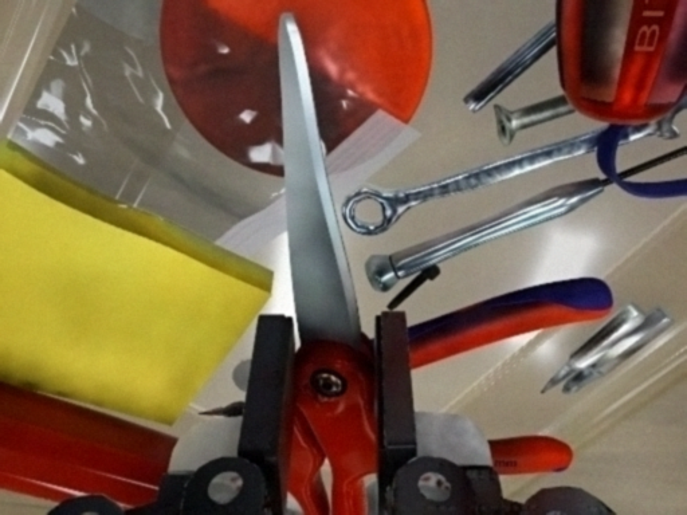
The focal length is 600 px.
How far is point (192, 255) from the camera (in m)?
0.156
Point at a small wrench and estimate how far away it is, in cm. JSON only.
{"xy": [391, 212], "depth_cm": 15.8}
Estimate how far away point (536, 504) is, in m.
0.086
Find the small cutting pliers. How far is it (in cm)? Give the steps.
Location: (544, 298)
Edges: (501, 295), (512, 336)
Apparent size = sqrt((512 - 501)^2 + (336 - 295)^2) = 42 px
Real size ≈ 1.2 cm
Distance from the camera = focal length * real size / apparent size = 600 * 1.2 / 42 = 17.1 cm
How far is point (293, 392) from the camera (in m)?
0.126
